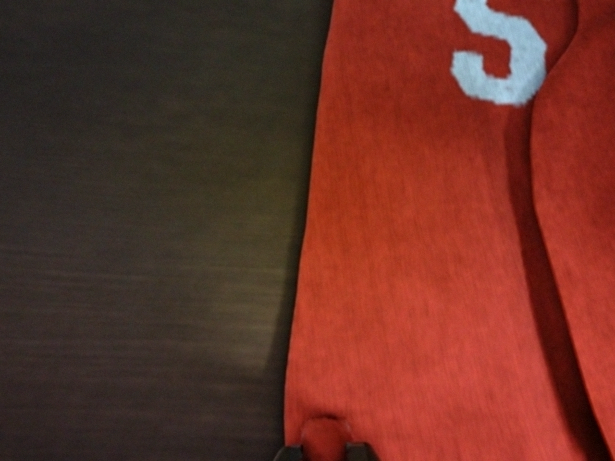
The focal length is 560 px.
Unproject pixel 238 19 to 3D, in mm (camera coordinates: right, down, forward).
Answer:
(-18, -55, 146)

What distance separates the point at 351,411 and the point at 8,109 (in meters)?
0.098

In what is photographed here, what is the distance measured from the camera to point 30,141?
0.123m

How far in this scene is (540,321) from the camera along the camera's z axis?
4.52 inches

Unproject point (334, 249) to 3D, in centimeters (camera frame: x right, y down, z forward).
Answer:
(0.6, 0.4, 11.6)

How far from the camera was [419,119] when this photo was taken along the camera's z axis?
12.9 cm

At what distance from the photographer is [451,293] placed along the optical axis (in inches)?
4.36

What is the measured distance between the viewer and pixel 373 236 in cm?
11.8

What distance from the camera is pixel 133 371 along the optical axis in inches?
4.18

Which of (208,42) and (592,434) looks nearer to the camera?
(592,434)

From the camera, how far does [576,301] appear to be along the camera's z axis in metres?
0.109

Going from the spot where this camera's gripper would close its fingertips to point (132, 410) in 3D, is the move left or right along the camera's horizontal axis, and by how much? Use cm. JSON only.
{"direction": "left", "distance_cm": 3.5}

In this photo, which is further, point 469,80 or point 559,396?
point 469,80

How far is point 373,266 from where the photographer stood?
115 millimetres

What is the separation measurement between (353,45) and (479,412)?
0.289ft

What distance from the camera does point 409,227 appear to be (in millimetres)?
118

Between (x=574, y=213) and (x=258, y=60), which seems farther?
(x=258, y=60)

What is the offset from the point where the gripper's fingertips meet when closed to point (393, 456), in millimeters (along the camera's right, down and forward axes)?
(12, -2, 3)

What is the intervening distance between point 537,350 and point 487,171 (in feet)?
0.126

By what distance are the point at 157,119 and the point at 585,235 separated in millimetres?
97

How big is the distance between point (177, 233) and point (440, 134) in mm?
62

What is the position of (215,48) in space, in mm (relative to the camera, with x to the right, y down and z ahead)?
(-23, -45, 141)

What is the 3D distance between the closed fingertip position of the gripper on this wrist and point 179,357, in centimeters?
3.5
